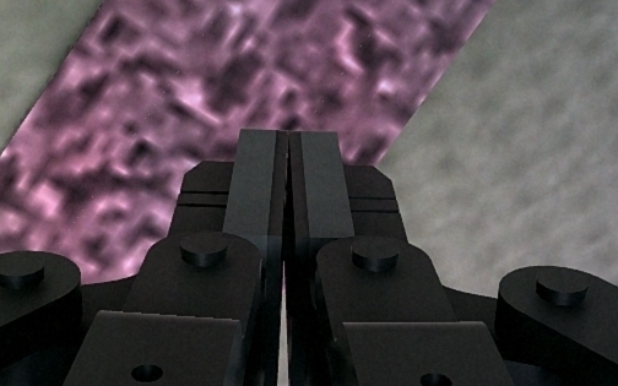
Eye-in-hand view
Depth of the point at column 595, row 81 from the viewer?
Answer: Approx. 212 millimetres
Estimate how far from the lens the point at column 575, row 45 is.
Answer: Approx. 207 millimetres
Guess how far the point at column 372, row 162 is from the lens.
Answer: Approx. 198 millimetres
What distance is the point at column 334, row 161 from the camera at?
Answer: Approx. 143 millimetres
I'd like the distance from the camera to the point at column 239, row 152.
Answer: Approx. 145 millimetres
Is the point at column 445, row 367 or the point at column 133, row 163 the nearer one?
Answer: The point at column 445, row 367
